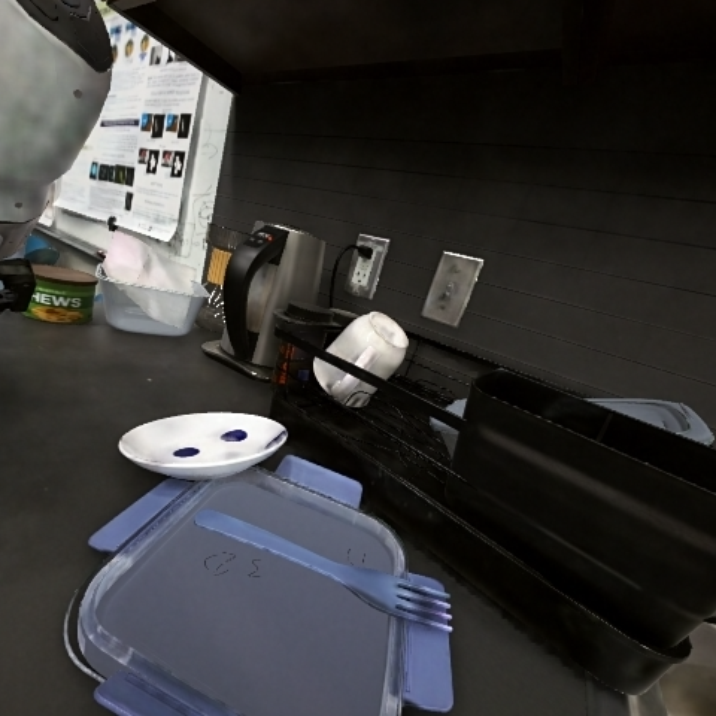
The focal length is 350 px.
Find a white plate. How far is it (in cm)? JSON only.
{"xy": [211, 443], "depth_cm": 32.8}
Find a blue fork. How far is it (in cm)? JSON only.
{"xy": [363, 582], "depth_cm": 22.4}
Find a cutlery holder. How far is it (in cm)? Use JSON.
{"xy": [546, 472], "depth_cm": 21.3}
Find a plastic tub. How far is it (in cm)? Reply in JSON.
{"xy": [140, 309], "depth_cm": 57.7}
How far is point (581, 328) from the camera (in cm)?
47.2
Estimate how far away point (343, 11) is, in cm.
49.9
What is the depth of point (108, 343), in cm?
53.1
